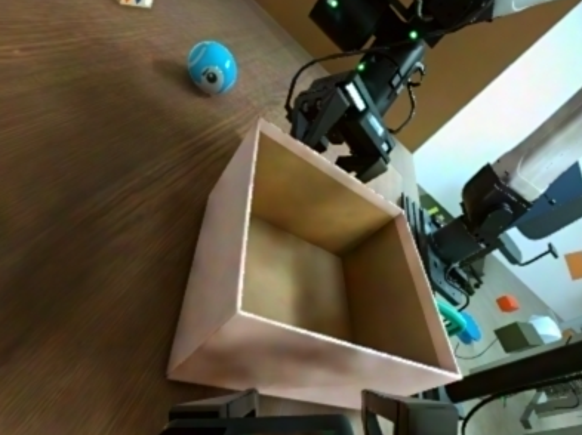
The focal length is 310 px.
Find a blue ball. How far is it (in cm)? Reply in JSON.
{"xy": [208, 64], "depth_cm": 37.5}
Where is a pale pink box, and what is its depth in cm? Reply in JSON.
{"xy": [317, 238], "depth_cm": 36.6}
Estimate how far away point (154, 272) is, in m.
0.23
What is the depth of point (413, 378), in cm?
21.8
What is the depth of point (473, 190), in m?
0.44
